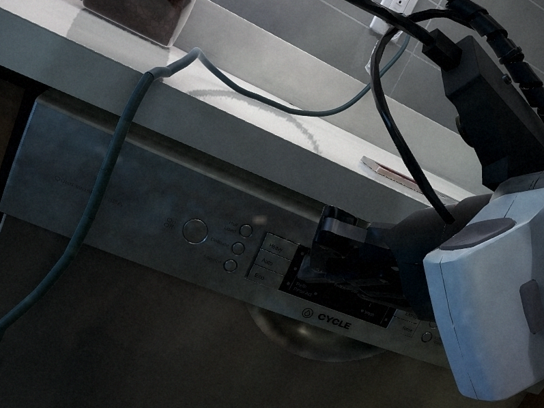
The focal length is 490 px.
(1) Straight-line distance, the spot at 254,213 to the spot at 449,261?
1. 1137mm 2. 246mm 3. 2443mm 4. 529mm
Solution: 2
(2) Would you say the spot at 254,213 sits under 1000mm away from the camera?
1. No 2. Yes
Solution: 2
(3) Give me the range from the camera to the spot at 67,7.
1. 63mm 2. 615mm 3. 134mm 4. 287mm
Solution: 2
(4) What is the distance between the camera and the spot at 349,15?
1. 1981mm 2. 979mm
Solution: 2
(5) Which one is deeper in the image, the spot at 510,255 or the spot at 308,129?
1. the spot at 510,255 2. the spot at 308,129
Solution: 2
